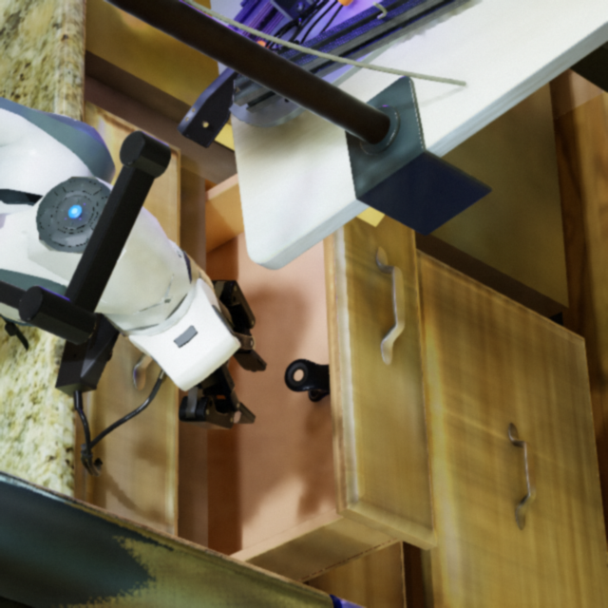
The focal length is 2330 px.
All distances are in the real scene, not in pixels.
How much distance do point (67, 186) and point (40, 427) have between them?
291 millimetres

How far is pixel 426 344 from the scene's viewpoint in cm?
251.8

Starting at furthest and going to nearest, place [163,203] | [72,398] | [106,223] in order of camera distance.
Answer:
[163,203] > [72,398] > [106,223]

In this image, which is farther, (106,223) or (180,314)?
(180,314)

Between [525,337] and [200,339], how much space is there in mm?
788

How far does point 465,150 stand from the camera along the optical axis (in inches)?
108.82

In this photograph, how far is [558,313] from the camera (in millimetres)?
2934

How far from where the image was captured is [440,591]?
93.28 inches

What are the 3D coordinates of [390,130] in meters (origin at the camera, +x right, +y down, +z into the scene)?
(0.070, -0.140, 1.888)

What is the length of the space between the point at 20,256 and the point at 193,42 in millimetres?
263

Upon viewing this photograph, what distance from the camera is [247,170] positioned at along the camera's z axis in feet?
6.642

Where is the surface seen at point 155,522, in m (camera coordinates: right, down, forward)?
(-0.138, 0.202, 2.165)

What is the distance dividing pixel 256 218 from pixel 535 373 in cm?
74.5

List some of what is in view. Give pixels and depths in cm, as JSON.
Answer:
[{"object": "black ring-ended handle", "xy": [311, 381], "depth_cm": 228.2}]

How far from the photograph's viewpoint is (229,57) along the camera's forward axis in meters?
1.784

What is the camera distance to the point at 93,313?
1.435m

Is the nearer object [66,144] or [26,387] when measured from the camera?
[66,144]

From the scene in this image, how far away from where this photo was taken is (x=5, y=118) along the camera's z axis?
194.8 centimetres
